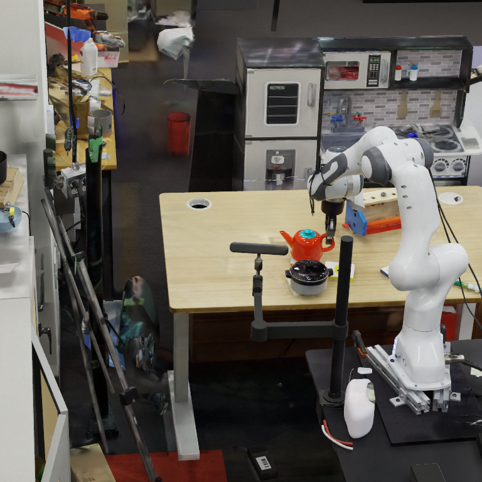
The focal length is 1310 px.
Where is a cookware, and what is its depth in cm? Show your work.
Position in the image: (301, 268)
Opposite edges: (289, 270), (328, 270)
Size in the image = 328 - 289 = 39 px
Real size ≈ 12.8 cm
Distance from the camera = focal length × real size / size in the image = 1310 × 12.8 / 39 = 429.9 cm
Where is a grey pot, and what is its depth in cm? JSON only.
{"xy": [304, 287], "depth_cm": 423.8}
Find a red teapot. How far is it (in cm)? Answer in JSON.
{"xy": [308, 252], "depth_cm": 438.3}
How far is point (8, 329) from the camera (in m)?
3.597
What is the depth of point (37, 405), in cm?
386.5
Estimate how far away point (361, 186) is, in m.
4.178
